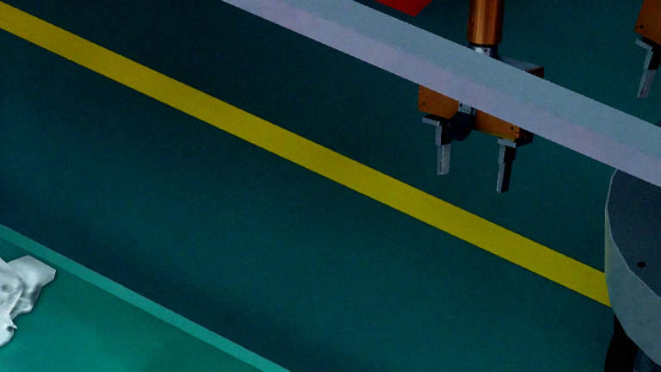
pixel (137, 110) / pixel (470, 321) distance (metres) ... 0.81
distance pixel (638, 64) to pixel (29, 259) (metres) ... 1.66
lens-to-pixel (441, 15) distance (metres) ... 4.61
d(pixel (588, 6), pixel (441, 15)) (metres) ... 0.27
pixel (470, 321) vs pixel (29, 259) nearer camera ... pixel (29, 259)
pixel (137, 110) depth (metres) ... 4.47
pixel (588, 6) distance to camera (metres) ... 4.59
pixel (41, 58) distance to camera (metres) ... 4.60
